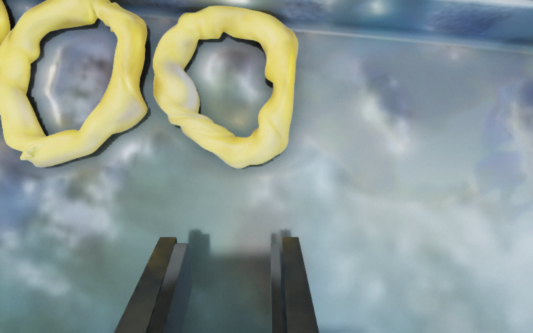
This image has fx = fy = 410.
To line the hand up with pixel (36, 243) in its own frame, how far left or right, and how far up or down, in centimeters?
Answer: left by 7.1 cm / down by 2.0 cm
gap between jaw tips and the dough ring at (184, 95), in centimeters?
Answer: approx. 6.3 cm
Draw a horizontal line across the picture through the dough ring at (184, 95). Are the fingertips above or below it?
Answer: below
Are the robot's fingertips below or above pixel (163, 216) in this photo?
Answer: below
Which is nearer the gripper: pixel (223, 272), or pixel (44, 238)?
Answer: pixel (223, 272)
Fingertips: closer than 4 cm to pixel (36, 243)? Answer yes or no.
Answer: no
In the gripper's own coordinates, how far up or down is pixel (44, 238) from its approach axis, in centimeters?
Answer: down by 1.8 cm
